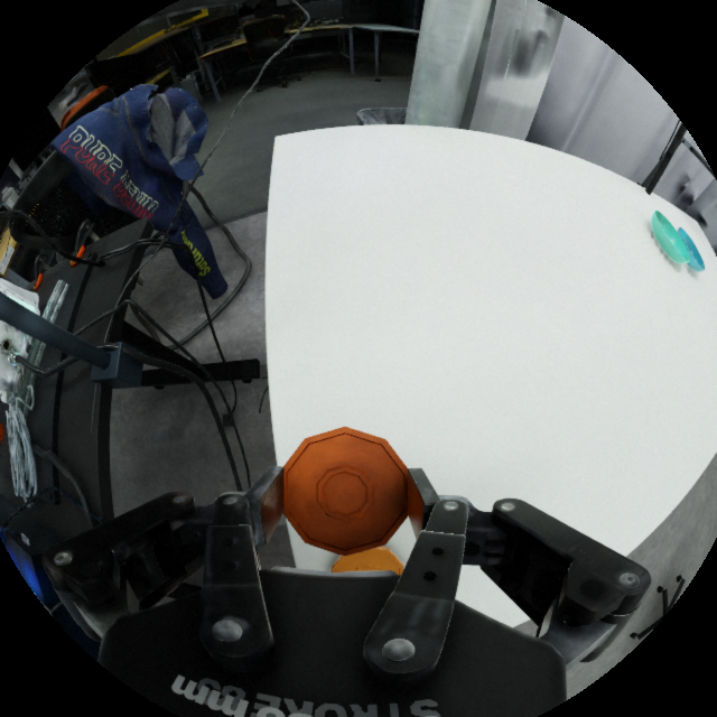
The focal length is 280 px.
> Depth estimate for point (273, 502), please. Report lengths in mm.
Approximately 99 millimetres
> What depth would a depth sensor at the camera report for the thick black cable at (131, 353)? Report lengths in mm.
Approximately 277 millimetres
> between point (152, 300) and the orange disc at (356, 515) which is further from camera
Point (152, 300)
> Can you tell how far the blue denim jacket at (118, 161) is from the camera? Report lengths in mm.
Approximately 340 millimetres
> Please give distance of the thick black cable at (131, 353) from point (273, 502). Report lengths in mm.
Approximately 324 millimetres
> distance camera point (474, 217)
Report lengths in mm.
Approximately 302 millimetres
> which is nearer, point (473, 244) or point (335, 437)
Point (335, 437)
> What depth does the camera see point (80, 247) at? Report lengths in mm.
Approximately 317 millimetres
